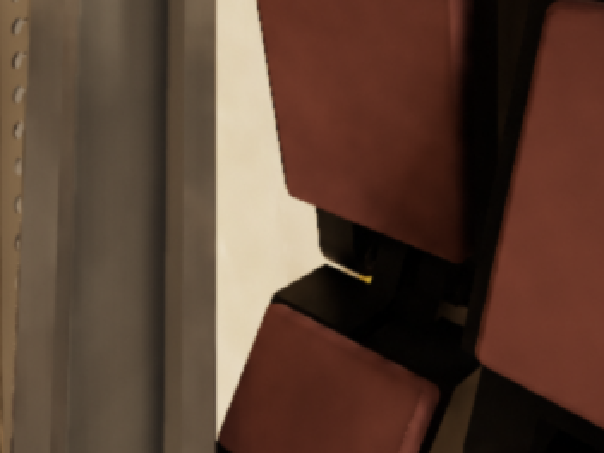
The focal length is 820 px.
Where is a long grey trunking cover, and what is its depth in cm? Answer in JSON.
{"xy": [155, 247], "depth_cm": 10.6}
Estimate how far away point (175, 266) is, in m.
0.099
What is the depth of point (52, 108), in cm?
9.8
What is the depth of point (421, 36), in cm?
7.0
